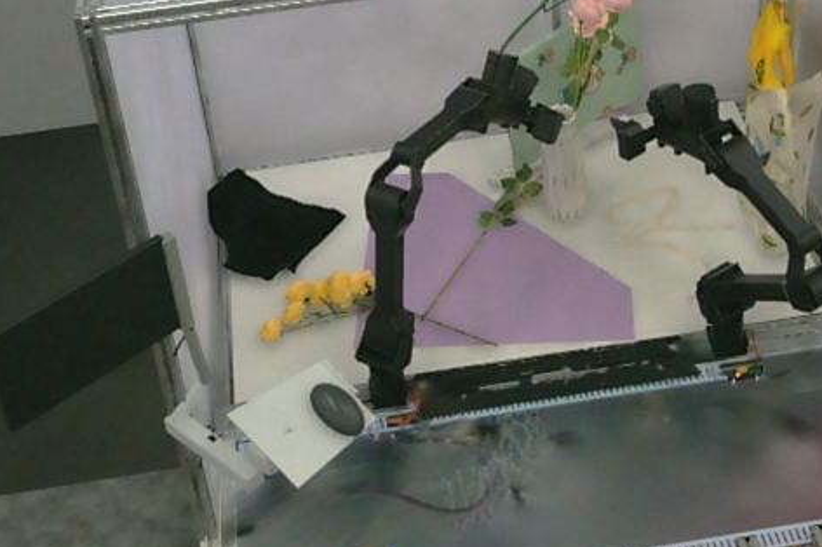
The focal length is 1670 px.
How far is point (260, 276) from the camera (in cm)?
323.8
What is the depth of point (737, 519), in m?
2.647
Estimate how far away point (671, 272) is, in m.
3.171
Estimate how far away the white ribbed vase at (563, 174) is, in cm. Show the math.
True size ≈ 24.7 cm
Endpoints: (556, 104), (569, 222)
Size in pixels = √((569 − 556)² + (222 − 104)²) = 119 px
Depth = focal length × true size ÷ size in pixels = 1670 × 24.7 ÷ 119 = 346.6 cm
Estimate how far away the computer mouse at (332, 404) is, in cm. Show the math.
True size ≈ 9.7 cm
Endpoints: (314, 386), (361, 433)
Size in pixels = √((361 − 314)² + (433 − 386)²) = 66 px
Depth = focal length × true size ÷ size in pixels = 1670 × 9.7 ÷ 66 = 245.4 cm
